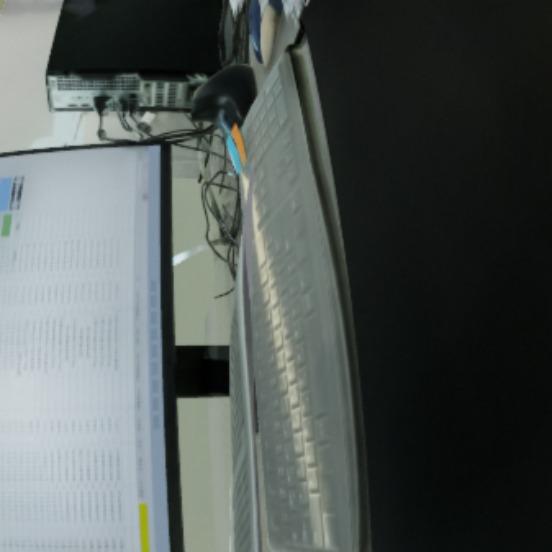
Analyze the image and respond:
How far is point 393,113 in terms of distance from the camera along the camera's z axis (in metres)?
0.292

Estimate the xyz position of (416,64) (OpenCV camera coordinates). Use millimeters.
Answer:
(77, -116, 264)

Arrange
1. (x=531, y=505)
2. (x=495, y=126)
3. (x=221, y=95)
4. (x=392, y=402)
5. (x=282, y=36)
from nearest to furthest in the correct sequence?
(x=531, y=505) < (x=495, y=126) < (x=392, y=402) < (x=282, y=36) < (x=221, y=95)

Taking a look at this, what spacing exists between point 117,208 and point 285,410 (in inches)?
14.09

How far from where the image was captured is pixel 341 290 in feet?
1.176

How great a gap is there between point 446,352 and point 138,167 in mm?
523

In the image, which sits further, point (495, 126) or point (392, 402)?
point (392, 402)

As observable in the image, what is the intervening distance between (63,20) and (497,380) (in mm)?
906

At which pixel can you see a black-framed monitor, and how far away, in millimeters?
[22, 470], 474 millimeters

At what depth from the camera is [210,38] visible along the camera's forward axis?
0.842 m

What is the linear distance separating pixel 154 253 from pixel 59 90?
0.380 m

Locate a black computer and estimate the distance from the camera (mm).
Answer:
(156, 41), 811 mm

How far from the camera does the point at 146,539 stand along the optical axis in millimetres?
471

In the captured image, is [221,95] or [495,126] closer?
[495,126]

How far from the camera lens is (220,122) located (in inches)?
25.09

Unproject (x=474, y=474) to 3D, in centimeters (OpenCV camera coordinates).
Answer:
(8.8, 8.3, 20.5)

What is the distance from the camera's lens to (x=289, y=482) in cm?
38.4

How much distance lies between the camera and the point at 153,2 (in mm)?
868

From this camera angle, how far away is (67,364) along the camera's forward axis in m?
0.533
